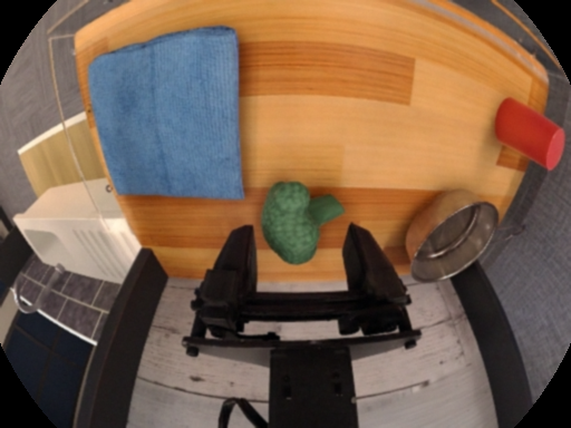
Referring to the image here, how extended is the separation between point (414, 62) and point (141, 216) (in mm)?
229

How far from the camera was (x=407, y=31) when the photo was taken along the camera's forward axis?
76 millimetres

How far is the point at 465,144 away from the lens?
115mm

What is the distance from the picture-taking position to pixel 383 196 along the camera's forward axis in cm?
14.6

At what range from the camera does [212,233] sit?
0.553 ft

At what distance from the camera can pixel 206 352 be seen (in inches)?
2.85

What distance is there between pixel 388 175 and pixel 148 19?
7.22 inches

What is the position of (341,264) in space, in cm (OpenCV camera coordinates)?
(5.3, 4.7, 19.3)

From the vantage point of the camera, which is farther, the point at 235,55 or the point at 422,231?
the point at 422,231

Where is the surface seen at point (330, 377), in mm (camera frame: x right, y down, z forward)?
(15, 53, 55)

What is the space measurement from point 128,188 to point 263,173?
0.10m

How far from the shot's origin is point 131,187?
131 millimetres

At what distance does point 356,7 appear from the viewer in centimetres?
7.1

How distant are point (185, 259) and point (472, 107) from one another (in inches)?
10.72

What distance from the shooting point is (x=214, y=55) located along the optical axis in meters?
0.08

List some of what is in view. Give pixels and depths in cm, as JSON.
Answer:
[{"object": "green toy broccoli", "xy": [287, 231], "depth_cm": 10.8}, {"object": "red cup", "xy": [511, 133], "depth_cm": 8.6}, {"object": "blue napkin", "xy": [168, 113], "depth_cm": 10.0}, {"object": "silver metal pan", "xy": [449, 214], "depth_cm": 12.0}]

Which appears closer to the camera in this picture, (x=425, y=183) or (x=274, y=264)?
(x=425, y=183)

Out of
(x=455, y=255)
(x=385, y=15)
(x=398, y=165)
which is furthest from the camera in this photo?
(x=455, y=255)
